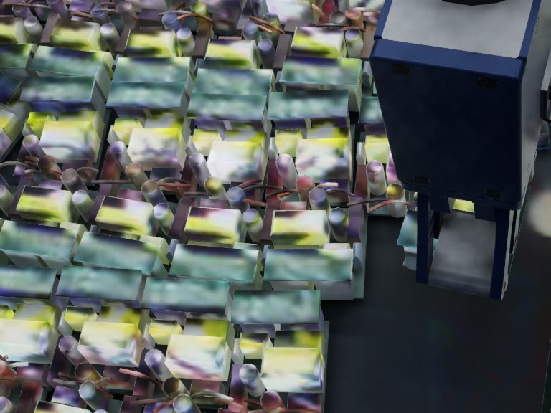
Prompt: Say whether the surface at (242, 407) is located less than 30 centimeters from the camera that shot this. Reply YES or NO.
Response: NO

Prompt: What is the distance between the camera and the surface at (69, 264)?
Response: around 54.1 centimeters

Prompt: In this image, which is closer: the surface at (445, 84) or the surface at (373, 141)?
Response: the surface at (445, 84)

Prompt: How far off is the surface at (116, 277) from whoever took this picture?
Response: around 51.8 centimeters

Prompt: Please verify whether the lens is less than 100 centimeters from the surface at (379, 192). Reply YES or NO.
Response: YES

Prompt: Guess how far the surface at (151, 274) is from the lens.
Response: around 52.4 centimeters

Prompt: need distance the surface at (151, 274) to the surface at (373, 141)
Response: around 13.3 centimeters

